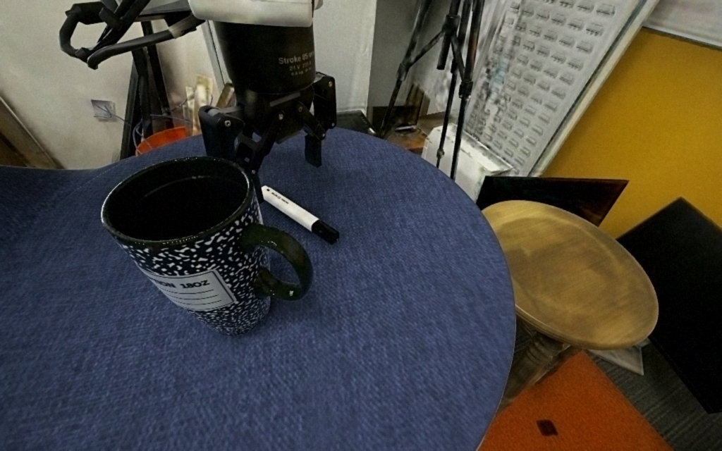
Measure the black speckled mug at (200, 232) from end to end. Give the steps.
Actual span ≈ 16.1 cm
Endpoints: (150, 165), (264, 318)
Span in the image = √((264 - 150)² + (318 - 165)²) = 191 px
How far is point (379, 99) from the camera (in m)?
2.026
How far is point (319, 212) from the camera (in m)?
0.403
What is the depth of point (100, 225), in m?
0.356
